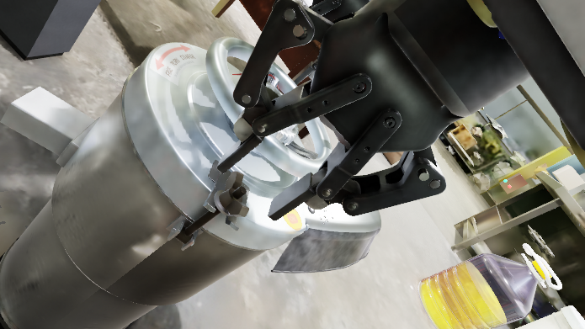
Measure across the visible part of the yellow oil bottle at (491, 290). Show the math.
Actual size ~ 51.1 cm
Opposite edges: (428, 317), (549, 266)
Apparent size = sqrt((549 - 428)**2 + (317 - 266)**2) = 131 px
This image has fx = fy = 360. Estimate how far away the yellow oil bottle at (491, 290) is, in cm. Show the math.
Distance = focal length * actual size / apparent size = 360 * 51.1 / 131 = 140.4 cm
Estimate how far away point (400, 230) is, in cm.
194.3
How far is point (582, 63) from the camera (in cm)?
9.1
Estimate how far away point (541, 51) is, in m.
0.096
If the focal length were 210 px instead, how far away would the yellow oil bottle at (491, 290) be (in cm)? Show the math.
Distance = focal length * actual size / apparent size = 210 * 51.1 / 131 = 81.9 cm
